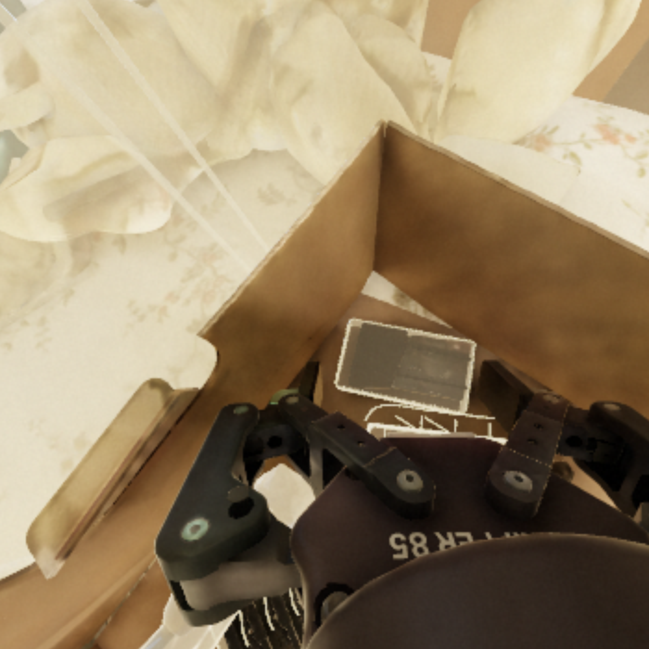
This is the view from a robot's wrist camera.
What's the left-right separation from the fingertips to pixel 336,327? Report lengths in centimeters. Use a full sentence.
The arm's lateral step to align the jaws with pixel 336,327 is 3.6 cm to the left.

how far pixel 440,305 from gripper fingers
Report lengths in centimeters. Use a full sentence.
Distance from the claw tips to pixel 440,305 is estimated at 4.5 cm.

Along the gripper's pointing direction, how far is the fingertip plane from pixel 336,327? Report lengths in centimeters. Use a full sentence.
In the pointing direction, the distance still to close between the jaws and pixel 336,327 is 2.7 cm.

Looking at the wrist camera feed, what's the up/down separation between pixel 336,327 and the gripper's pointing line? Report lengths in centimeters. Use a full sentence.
The vertical component of pixel 336,327's offset from the gripper axis, in the wrist image, is 1.6 cm up.

